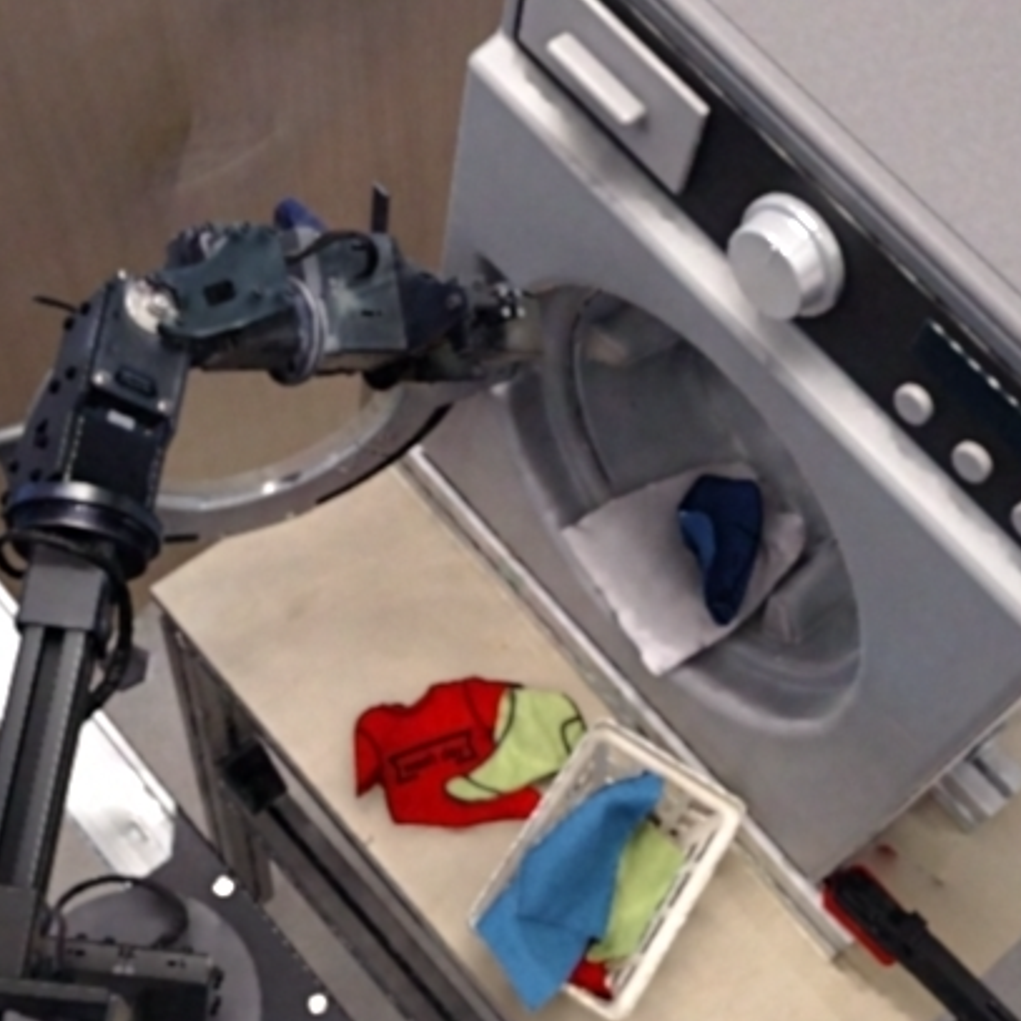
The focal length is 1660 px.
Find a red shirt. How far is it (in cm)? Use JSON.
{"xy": [455, 743], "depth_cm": 98.9}
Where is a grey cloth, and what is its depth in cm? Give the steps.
Location: (666, 628)
Endpoints: (610, 605), (775, 497)
Apparent span = √((775 − 610)² + (605 − 497)²) = 197 px
Real span ≈ 11.6 cm
Depth = focal length × real span / apparent span = 1660 × 11.6 / 197 = 97.7 cm
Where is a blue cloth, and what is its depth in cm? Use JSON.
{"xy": [533, 934], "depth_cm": 88.8}
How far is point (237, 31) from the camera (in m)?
1.317
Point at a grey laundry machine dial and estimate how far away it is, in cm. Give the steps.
Location: (778, 247)
Endpoints: (742, 218), (829, 305)
Apparent span = √((829 − 742)² + (305 − 218)²) = 123 px
Real span ≈ 5.0 cm
Depth = focal length × real span / apparent span = 1660 × 5.0 / 123 = 67.5 cm
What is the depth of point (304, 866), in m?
1.233
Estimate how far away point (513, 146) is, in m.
0.739
